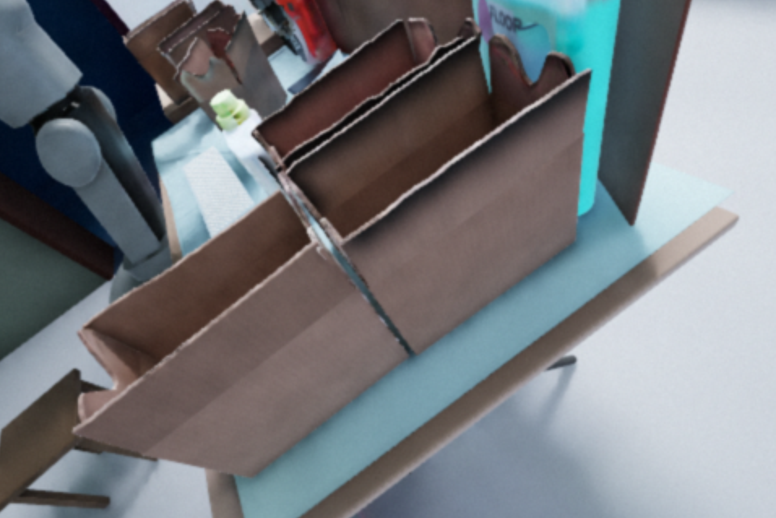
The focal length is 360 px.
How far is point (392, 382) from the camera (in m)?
0.374
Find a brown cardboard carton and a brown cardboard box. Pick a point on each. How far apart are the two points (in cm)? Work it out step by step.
Brown cardboard carton: pixel (336, 85), depth ≈ 40.4 cm
Brown cardboard box: pixel (442, 203), depth ≈ 25.4 cm
Difference across the image ≈ 18.6 cm
Depth difference = 40.4 − 25.4 = 15.0 cm
Straight-line distance = √(difference across the image² + depth difference²) = √(18.6² + 15.0²) = 23.9 cm
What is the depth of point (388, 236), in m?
0.251
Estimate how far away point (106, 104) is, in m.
0.990
